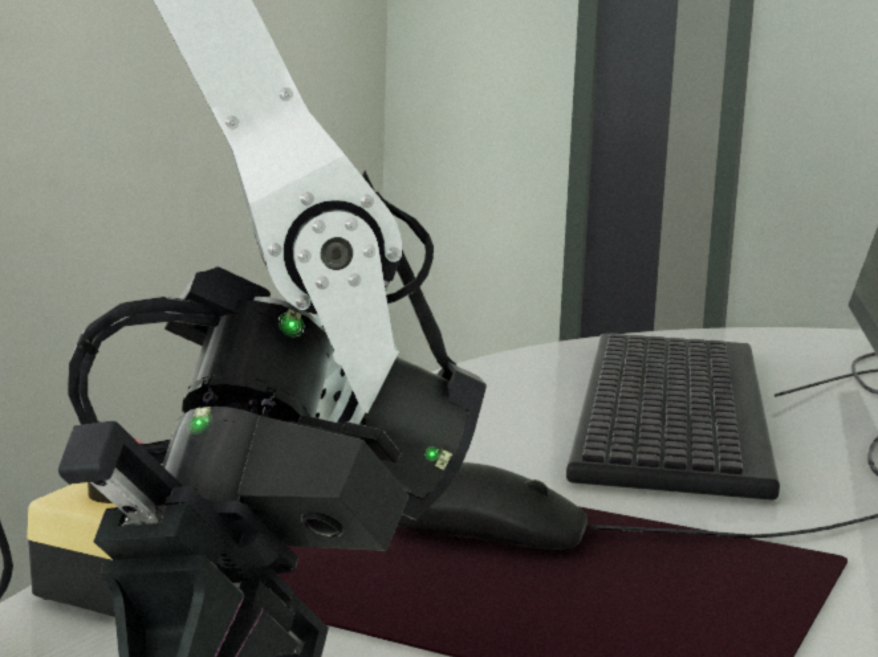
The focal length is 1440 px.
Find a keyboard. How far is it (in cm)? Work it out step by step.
Pixel: (647, 396)
Opposite edges: (582, 406), (766, 422)
Apparent size = sqrt((766 - 582)^2 + (422 - 406)^2) = 185 px
Real size: about 14.7 cm
Distance from the camera = focal length * real size / apparent size = 1440 * 14.7 / 185 = 114.4 cm
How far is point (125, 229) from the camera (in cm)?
232.4
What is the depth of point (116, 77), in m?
2.250
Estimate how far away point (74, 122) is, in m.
2.181
